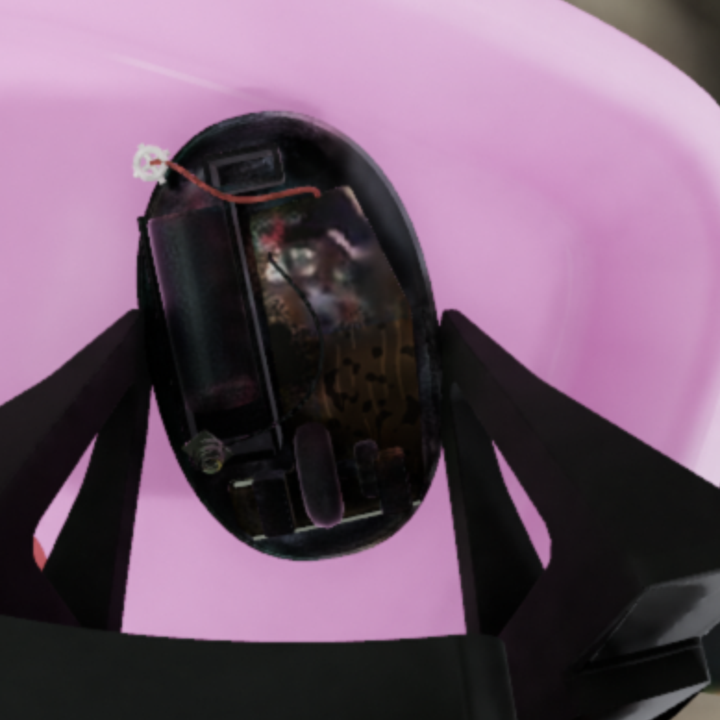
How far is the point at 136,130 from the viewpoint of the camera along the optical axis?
0.389 ft

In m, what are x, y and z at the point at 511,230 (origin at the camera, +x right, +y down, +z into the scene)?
(0.032, -0.026, 0.130)

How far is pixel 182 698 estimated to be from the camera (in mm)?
47

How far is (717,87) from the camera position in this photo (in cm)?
13.1

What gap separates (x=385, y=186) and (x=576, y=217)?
1.65 inches

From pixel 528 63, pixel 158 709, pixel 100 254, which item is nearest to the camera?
pixel 158 709

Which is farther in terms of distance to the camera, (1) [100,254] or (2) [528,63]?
(1) [100,254]

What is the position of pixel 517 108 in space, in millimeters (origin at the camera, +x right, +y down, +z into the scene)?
(29, -44, 106)

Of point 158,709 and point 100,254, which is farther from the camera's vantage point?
point 100,254

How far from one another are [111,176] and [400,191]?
0.060m

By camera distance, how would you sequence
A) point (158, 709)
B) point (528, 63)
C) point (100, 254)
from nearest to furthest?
point (158, 709) < point (528, 63) < point (100, 254)

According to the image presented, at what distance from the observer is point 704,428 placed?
0.108 metres

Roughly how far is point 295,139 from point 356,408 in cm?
5.3

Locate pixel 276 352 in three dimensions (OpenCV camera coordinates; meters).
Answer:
(-0.015, -0.001, 0.117)

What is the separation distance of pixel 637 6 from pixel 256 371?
12.0cm

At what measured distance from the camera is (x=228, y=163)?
0.118 m

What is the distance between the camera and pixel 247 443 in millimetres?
127

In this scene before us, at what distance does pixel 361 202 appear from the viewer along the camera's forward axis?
0.401 ft

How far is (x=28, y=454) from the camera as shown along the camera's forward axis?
0.226ft

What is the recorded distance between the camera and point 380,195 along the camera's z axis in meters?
0.120

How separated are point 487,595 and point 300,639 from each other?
2.40 inches

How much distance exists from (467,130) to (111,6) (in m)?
0.074
